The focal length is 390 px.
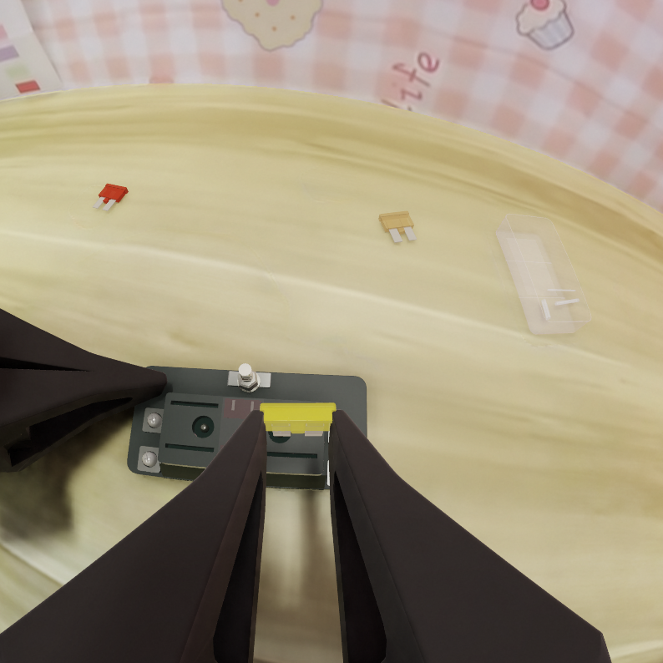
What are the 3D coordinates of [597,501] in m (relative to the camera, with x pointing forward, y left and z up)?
(0.154, -0.139, -0.084)

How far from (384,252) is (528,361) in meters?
0.095

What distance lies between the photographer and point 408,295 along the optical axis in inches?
7.55

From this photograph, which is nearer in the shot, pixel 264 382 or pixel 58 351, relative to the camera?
pixel 58 351

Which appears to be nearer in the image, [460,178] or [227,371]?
[227,371]

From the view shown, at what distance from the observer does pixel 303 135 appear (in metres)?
0.241

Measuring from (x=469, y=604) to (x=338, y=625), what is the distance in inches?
5.07

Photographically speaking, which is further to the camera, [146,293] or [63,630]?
[146,293]

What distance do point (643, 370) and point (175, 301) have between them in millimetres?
277

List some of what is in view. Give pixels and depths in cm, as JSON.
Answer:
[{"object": "yellow fuse", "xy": [311, 422], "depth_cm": 8.8}, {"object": "clear plastic box", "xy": [537, 279], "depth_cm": 20.7}, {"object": "amber fuse", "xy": [396, 227], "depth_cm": 20.6}]

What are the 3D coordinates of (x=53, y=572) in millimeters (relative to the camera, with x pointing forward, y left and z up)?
(115, 121, -106)

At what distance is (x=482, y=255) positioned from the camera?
20.9 centimetres

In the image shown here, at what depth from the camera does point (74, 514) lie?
0.423ft

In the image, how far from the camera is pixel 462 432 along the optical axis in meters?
0.164

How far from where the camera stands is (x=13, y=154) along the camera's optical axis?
0.737ft

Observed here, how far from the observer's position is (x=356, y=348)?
0.579 feet

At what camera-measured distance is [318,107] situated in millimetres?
259

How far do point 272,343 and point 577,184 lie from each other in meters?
0.274
